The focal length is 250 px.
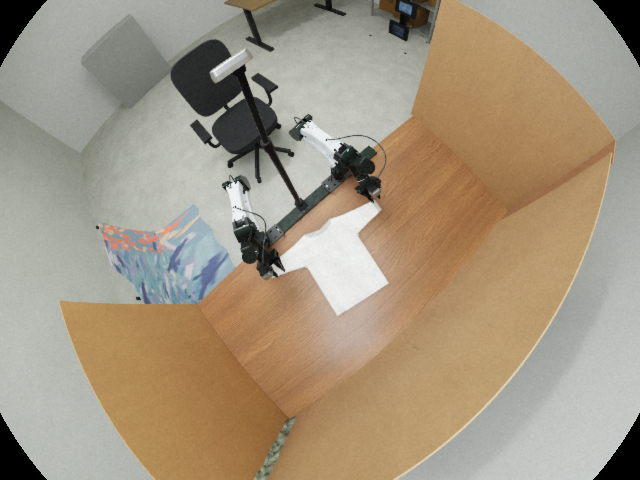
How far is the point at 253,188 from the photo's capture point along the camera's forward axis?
2125 millimetres

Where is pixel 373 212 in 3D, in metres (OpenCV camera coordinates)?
(0.261, -0.134, 1.198)

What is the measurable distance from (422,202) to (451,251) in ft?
0.940

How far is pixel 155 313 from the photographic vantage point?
839mm

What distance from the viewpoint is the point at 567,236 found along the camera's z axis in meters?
0.413

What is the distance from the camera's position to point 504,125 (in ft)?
2.615

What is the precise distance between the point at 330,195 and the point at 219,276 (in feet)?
4.146

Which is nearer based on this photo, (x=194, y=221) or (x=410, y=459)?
(x=410, y=459)

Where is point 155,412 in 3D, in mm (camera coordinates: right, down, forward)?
(-469, 492, 485)

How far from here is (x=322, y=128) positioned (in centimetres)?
218.4

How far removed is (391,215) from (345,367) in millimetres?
762

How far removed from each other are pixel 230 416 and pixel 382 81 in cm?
297.5

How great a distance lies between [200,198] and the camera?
2172 mm

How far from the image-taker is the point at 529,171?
0.826m

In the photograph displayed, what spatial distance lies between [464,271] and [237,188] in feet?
3.503

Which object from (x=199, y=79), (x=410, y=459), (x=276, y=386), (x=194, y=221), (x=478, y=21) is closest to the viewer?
(x=410, y=459)

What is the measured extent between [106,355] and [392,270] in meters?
1.172

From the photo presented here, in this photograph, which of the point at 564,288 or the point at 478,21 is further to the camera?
the point at 478,21

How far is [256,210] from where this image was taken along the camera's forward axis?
207.7 centimetres

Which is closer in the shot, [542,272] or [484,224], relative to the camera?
[542,272]

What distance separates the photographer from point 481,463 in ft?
2.260

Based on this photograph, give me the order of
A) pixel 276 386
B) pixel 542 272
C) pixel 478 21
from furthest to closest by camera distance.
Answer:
pixel 276 386, pixel 478 21, pixel 542 272

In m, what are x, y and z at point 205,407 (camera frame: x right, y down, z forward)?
(-0.400, 0.586, 0.676)
